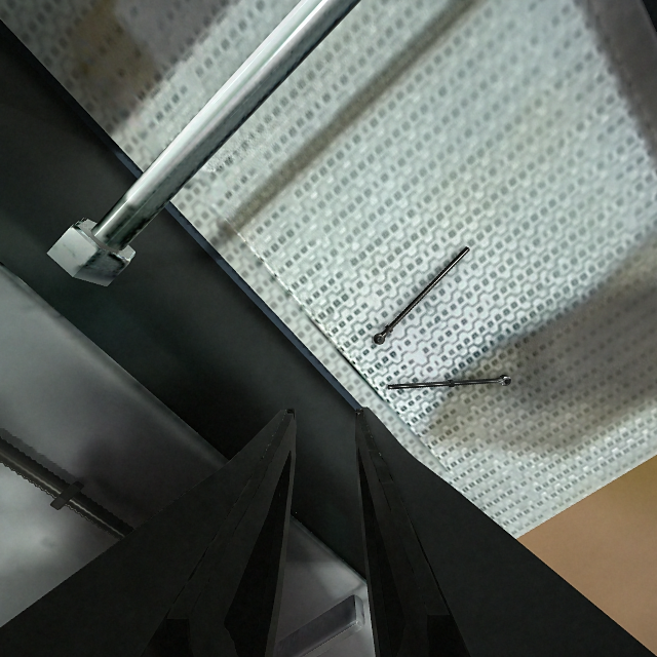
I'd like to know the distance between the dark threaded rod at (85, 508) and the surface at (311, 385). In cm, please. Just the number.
15.7
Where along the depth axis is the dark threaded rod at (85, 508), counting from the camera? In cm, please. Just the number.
9.5
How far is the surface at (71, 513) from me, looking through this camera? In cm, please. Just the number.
10.5
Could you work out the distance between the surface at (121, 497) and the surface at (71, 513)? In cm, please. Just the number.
2.4
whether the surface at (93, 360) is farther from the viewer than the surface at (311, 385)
No
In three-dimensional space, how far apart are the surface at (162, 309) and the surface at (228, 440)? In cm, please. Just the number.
7.7
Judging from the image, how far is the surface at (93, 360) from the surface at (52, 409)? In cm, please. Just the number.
2.7
